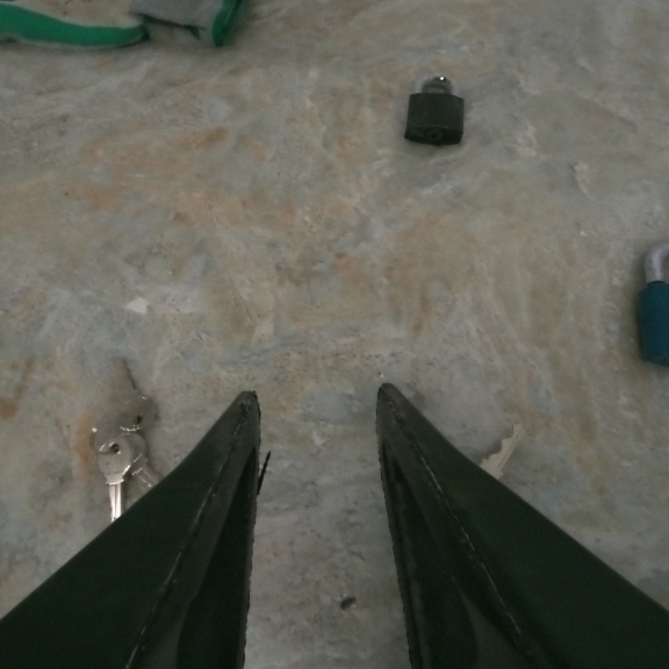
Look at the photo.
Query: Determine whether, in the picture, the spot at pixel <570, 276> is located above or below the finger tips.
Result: Above
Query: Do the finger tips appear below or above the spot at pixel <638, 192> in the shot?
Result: Below
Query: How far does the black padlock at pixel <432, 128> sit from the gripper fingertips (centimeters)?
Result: Roughly 18.3 centimetres
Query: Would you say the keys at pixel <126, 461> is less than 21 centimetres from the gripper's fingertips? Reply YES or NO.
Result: YES
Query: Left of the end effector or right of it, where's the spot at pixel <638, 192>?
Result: Right
